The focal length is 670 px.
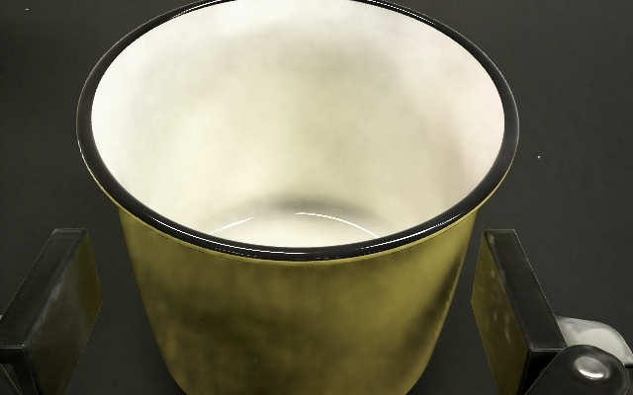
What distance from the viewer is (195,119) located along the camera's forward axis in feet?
0.62

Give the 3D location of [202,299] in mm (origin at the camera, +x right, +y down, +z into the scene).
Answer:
(-23, 21, 137)

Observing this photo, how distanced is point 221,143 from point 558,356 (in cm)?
12.3

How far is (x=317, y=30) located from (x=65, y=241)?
89 mm

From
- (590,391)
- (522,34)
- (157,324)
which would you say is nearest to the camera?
(590,391)

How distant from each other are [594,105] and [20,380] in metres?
0.26

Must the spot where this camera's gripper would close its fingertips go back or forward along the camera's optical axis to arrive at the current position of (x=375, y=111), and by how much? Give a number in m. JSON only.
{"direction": "forward", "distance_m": 0.034}

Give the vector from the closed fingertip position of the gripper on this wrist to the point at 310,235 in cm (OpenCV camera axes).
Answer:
(0.5, 0.5, 6.0)

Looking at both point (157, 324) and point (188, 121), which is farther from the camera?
point (188, 121)

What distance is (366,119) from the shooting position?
20.0 centimetres

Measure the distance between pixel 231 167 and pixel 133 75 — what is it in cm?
5.5

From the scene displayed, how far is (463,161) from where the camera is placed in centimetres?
16.6

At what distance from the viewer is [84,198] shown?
0.25 m

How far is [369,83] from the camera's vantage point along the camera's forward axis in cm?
19.1

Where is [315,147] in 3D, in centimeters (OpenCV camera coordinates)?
(0.0, -1.6, 21.3)

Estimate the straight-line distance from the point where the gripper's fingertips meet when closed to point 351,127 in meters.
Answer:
0.05

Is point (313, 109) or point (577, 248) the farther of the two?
point (577, 248)

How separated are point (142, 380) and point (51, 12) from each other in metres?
0.22

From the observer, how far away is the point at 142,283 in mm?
155

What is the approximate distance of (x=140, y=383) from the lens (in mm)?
193

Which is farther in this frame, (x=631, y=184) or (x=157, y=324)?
(x=631, y=184)

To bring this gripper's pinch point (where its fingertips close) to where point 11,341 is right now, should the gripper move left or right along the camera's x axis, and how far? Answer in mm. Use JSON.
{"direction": "left", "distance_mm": 45}

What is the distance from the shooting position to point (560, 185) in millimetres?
258

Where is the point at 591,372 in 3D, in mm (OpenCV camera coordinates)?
(43, 27, 105)

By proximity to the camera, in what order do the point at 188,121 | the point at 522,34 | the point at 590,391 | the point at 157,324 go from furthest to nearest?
the point at 522,34 > the point at 188,121 > the point at 157,324 > the point at 590,391

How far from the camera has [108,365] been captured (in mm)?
197

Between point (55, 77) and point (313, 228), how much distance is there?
15.1 cm
